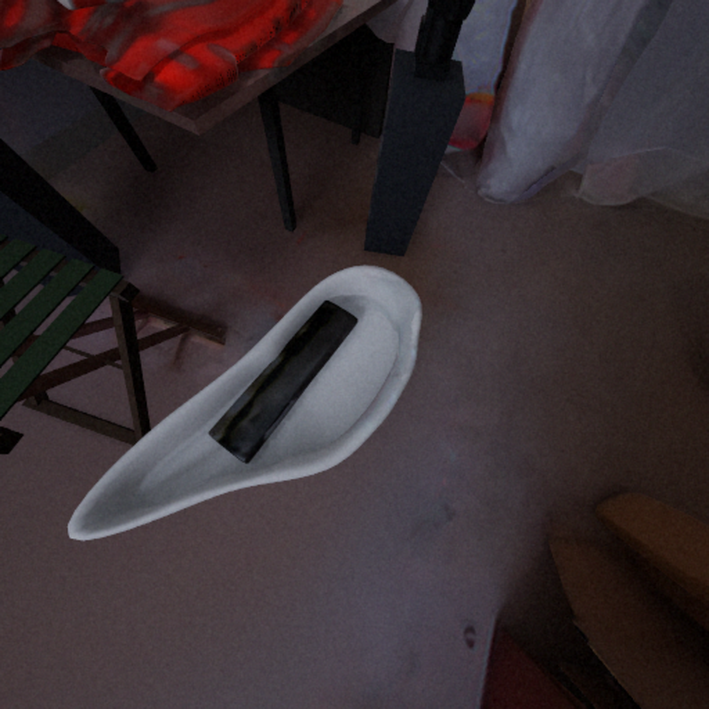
Of the flattened cardboard sheet at (x=651, y=632) and the stool at (x=32, y=316), the more distant from the viewpoint is the flattened cardboard sheet.
The distance from the folded cardboard sheet at (x=673, y=542) to the stool at (x=32, y=316) is 46.2 inches.
In the real scene, the flattened cardboard sheet at (x=651, y=632) and the tall white filled sack at (x=551, y=82) are separated by 52.5 inches, point to point.
The 3D distance between the long black packet at (x=312, y=349) and the spot at pixel (x=166, y=94) comes to 15.7 inches.
Measured in 3D, the distance from the spot at pixel (x=593, y=114) to the spot at pixel (x=578, y=114) is 1.7 inches.
